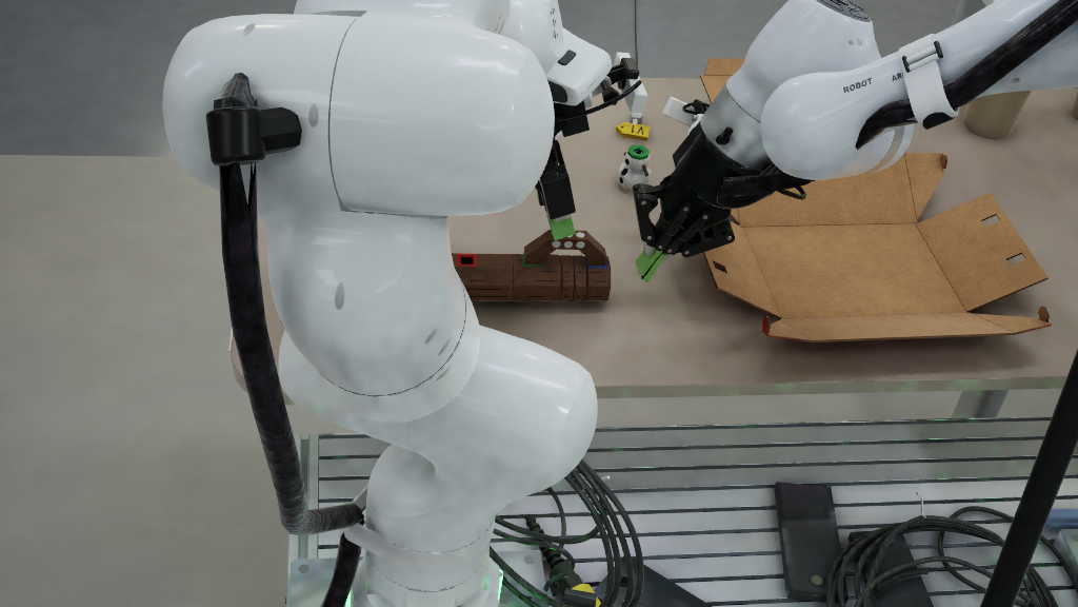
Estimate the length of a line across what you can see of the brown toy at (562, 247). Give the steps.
Actual size ≈ 8.7 cm
Endpoints: (524, 246), (605, 249)
Size in the image = √((605 - 524)² + (249 - 246)²) = 81 px
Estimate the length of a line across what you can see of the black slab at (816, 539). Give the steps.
Actual size ≈ 6.6 cm
Endpoints: (780, 544), (838, 537)
Size in the image = √((838 - 780)² + (544 - 537)²) = 58 px
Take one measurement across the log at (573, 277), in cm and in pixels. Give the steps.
Actual size ≈ 10.6 cm
Endpoints: (512, 277), (610, 277)
Size in the image = 610 - 512 = 98 px
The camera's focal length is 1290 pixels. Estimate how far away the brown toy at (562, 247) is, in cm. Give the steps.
Distance from the camera = focal length · actual size / size in the image = 1290 · 8.7 / 81 = 138.6 cm
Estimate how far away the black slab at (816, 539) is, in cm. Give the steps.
Distance from the camera = focal length · actual size / size in the image = 1290 · 6.6 / 58 = 146.8 cm
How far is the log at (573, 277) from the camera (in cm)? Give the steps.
Distance from the camera = focal length · actual size / size in the image = 1290 · 10.6 / 98 = 139.5 cm
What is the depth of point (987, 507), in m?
1.455
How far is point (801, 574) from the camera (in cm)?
134.4
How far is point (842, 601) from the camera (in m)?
1.308
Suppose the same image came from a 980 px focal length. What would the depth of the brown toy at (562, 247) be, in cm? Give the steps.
Distance from the camera = focal length · actual size / size in the image = 980 · 8.7 / 81 = 105.3 cm
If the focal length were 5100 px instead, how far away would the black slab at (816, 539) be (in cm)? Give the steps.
Distance from the camera = focal length · actual size / size in the image = 5100 · 6.6 / 58 = 580.3 cm
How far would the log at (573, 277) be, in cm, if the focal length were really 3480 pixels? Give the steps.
Distance from the camera = focal length · actual size / size in the image = 3480 · 10.6 / 98 = 376.4 cm
